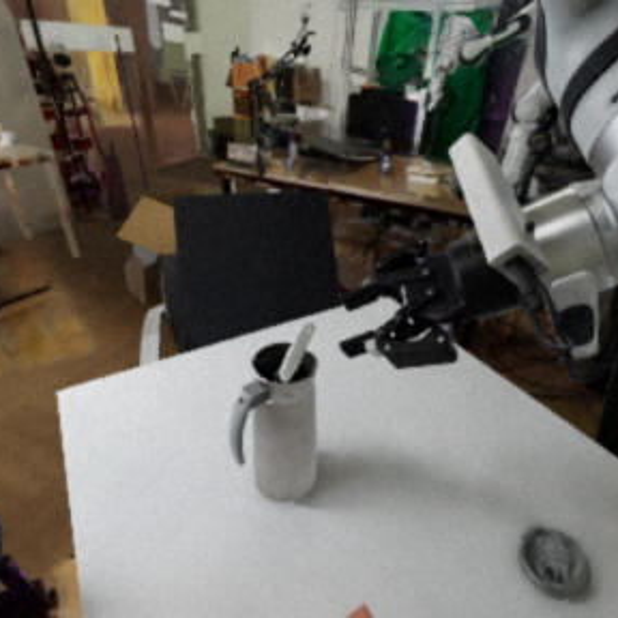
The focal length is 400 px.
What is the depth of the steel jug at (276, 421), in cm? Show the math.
Actual span ≈ 11.2 cm
Edges: (229, 421), (314, 421)
Span in the image = 314 - 229 = 85 px
Distance from the camera = focal length × actual span / span in the image = 400 × 11.2 / 85 = 52.7 cm
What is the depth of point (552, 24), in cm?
24.1
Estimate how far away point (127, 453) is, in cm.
64.7
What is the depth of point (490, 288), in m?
0.320
